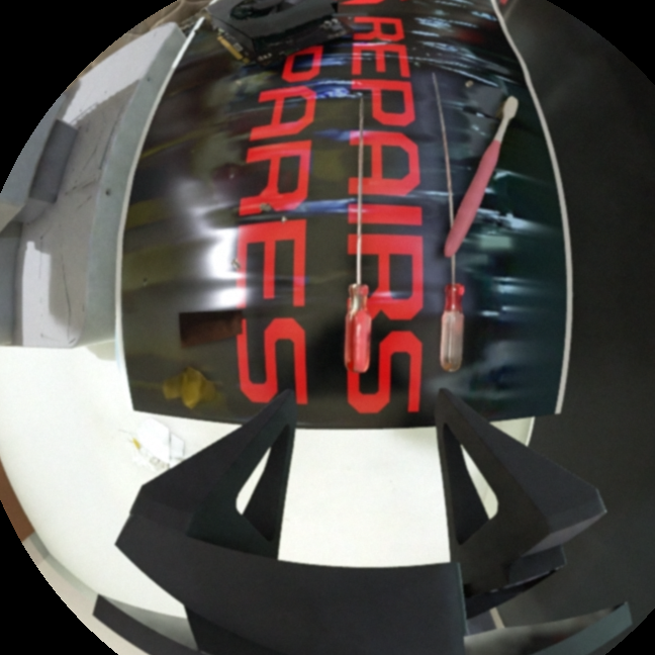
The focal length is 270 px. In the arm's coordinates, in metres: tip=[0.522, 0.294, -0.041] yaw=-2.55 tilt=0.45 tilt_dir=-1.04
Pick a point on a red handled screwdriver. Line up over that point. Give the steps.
Red handled screwdriver: pixel (357, 321)
Going straight down, the gripper lands at: (363, 370)
Error right in the image ≈ -0.003 m
Error up in the image ≈ 0.031 m
Image right, in the arm's axes = (cos(yaw), sin(yaw)) = (cos(-2.55), sin(-2.55)) = (-0.830, -0.558)
Image up, in the arm's axes = (-sin(yaw), cos(yaw)) = (0.558, -0.830)
Move = error right · image right + error up · image up = -0.003 · (-0.830, -0.558) + 0.031 · (0.558, -0.830) = (0.020, -0.024) m
New position = tip + move = (0.522, 0.294) + (0.020, -0.024) = (0.542, 0.270) m
Distance to move = √(0.020² + (-0.024)²) = 0.031 m
Lined up already (within 0.02 m)? 0.031 ≥ 0.02, so no
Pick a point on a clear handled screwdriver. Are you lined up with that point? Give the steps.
Clear handled screwdriver: pixel (451, 339)
Going straight down, the gripper lands at: (363, 370)
Error right in the image ≈ 0.056 m
Error up in the image ≈ 0.021 m
Image right, in the arm's axes = (cos(yaw), sin(yaw)) = (cos(-2.55), sin(-2.55)) = (-0.830, -0.558)
Image up, in the arm's axes = (-sin(yaw), cos(yaw)) = (0.558, -0.830)
Move = error right · image right + error up · image up = 0.056 · (-0.830, -0.558) + 0.021 · (0.558, -0.830) = (-0.035, -0.049) m
New position = tip + move = (0.522, 0.294) + (-0.035, -0.049) = (0.487, 0.245) m
Distance to move = √((-0.035)² + (-0.049)²) = 0.060 m
Lined up (within 0.02 m)? 0.060 ≥ 0.02, so no
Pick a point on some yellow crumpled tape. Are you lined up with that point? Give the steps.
Yellow crumpled tape: pixel (177, 387)
Going straight down, the gripper lands at: (363, 370)
Error right in the image ≈ -0.148 m
Error up in the image ≈ -0.020 m
Image right, in the arm's axes = (cos(yaw), sin(yaw)) = (cos(-2.55), sin(-2.55)) = (-0.830, -0.558)
Image up, in the arm's axes = (-sin(yaw), cos(yaw)) = (0.558, -0.830)
Move = error right · image right + error up · image up = -0.148 · (-0.830, -0.558) + (-0.020) · (0.558, -0.830) = (0.112, 0.099) m
New position = tip + move = (0.522, 0.294) + (0.112, 0.099) = (0.634, 0.393) m
Distance to move = √(0.112² + 0.099²) = 0.149 m
Lined up (within 0.02 m)? 0.149 ≥ 0.02, so no
